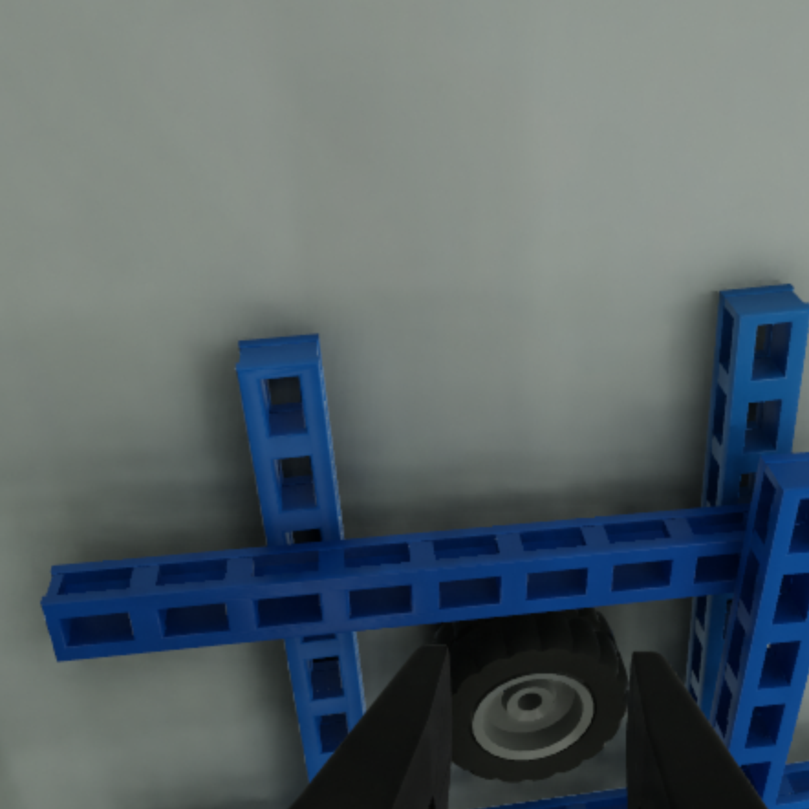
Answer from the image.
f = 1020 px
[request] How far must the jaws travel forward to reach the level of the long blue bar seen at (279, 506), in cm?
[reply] Looking down the gripper's axis, the fingertips are behind the long blue bar seen at (279, 506) by 2.6 cm.
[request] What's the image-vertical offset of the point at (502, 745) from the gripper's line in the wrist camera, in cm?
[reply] Measured in the wrist cam image, the point at (502, 745)'s vertical distance from the end effector's aim line is 4.1 cm down.
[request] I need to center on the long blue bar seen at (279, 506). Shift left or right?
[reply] With respect to the fingers, the long blue bar seen at (279, 506) is located on the left.
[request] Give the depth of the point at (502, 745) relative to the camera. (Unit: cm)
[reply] From where the picture was taken, the point at (502, 745) is about 15.4 cm away.
